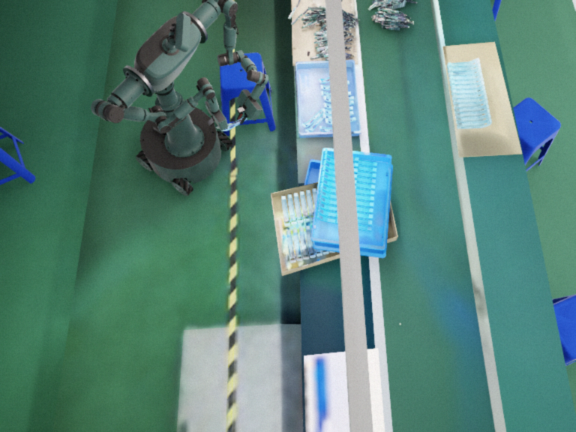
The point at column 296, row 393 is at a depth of 2.88 m.
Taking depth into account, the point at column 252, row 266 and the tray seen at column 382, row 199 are 1.18 m apart.
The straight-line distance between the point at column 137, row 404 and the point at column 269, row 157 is 1.74 m.
